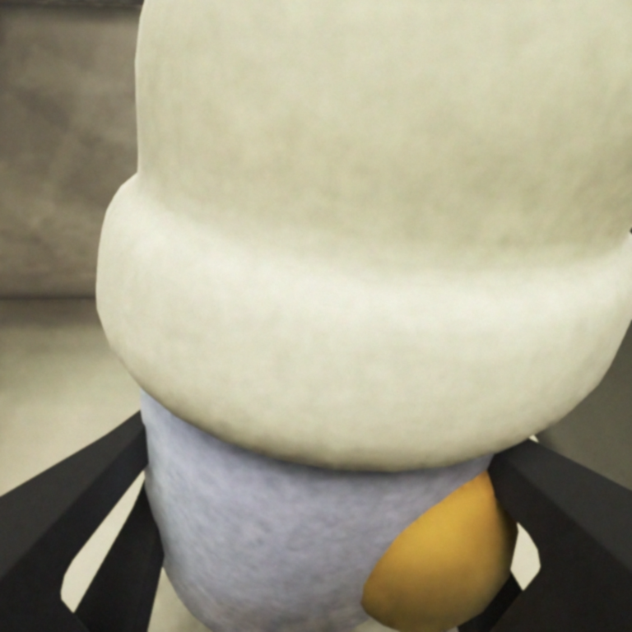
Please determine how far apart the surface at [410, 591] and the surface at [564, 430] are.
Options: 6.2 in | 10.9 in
6.2 in

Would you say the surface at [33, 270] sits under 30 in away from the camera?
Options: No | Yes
Yes

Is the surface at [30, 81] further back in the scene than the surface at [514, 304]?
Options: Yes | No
Yes

